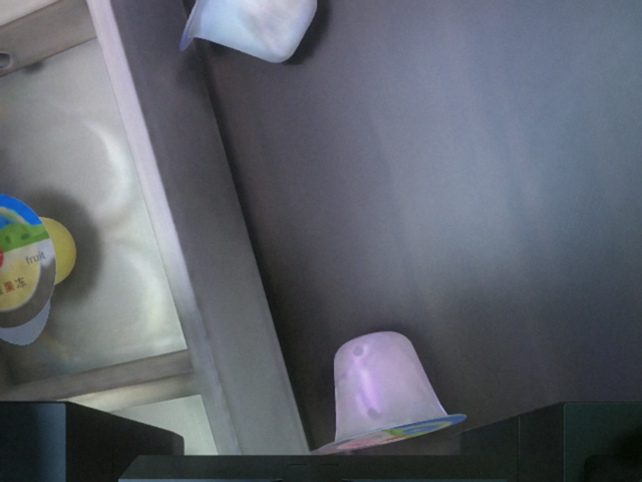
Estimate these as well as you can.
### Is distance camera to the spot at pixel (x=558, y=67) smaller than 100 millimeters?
no

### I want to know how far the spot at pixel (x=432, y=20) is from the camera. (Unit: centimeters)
approximately 23.7 centimeters

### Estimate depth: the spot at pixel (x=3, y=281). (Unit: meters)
approximately 0.265 meters

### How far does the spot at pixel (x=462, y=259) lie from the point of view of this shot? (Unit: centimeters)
approximately 24.5 centimeters

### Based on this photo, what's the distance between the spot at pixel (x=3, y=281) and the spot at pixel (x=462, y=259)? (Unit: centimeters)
approximately 16.4 centimeters

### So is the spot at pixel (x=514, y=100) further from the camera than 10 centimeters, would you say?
yes

